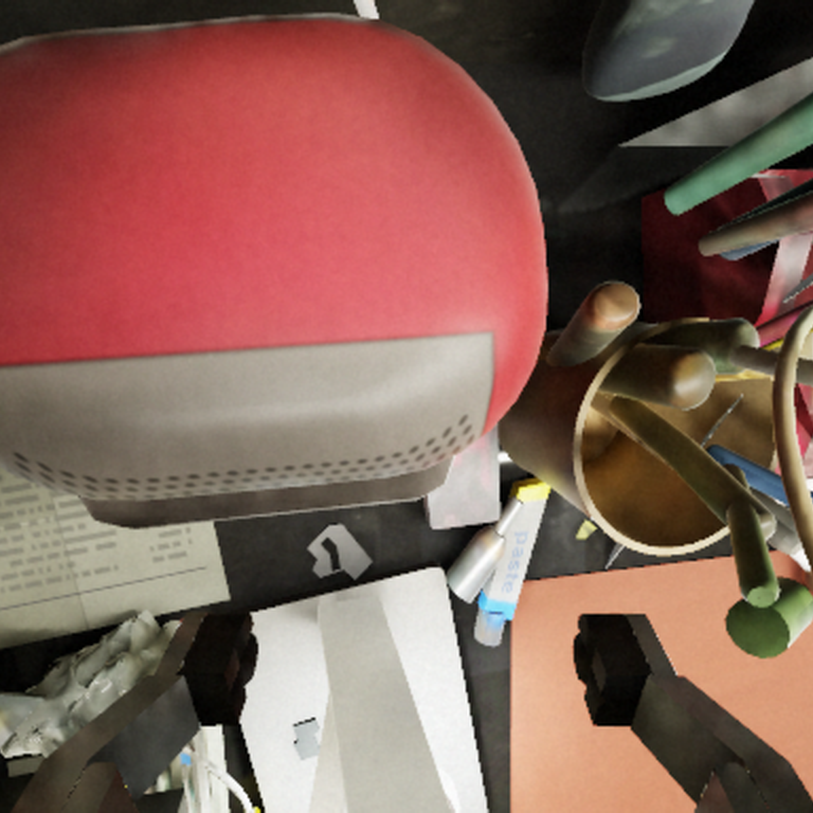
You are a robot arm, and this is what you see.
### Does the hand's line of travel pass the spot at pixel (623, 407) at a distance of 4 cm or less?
No.

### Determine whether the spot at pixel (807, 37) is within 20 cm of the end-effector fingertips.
No.

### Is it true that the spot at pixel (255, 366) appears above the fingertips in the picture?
Yes.

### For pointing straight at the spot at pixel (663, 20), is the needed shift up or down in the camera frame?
Up.

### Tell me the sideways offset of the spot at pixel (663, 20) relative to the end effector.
Right 7.0 cm.

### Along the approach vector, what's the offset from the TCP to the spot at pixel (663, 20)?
9.1 cm.

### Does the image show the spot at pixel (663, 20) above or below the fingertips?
Above.

